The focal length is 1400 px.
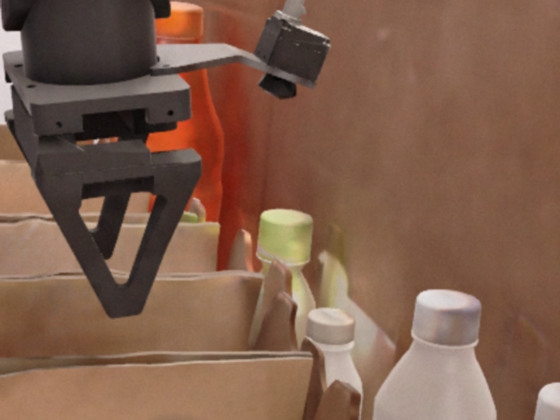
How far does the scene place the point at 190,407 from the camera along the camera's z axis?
0.664 metres

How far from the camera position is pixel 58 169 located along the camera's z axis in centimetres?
55.9

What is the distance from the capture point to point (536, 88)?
27.53 inches

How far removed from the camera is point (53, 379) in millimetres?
643

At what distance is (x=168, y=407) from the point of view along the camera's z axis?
661 mm

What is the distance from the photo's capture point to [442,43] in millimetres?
798

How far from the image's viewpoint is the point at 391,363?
864mm

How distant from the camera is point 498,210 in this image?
735 millimetres

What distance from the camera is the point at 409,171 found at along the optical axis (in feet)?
2.755
